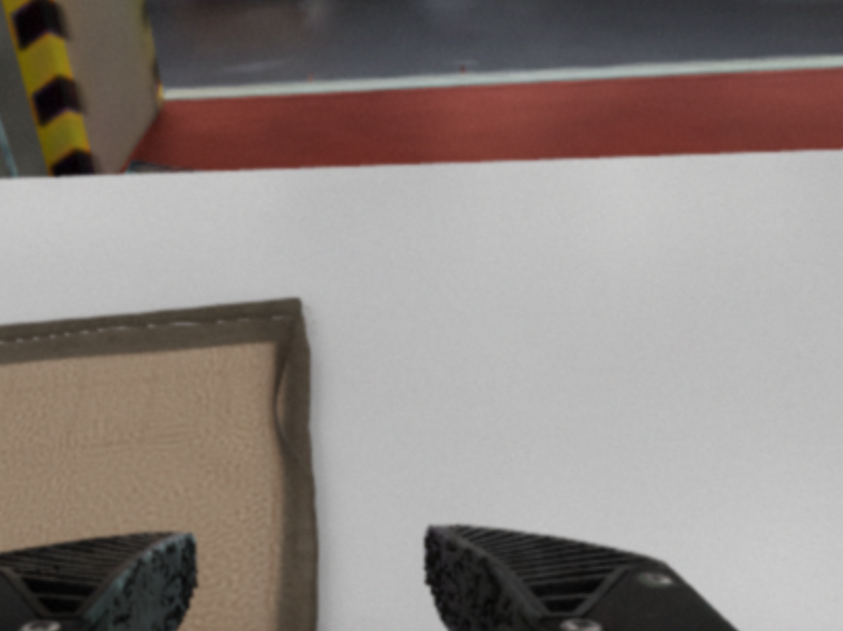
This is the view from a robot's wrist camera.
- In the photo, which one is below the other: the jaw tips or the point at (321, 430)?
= the jaw tips
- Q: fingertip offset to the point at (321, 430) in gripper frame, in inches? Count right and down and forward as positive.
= +0.1, -0.1, +5.5
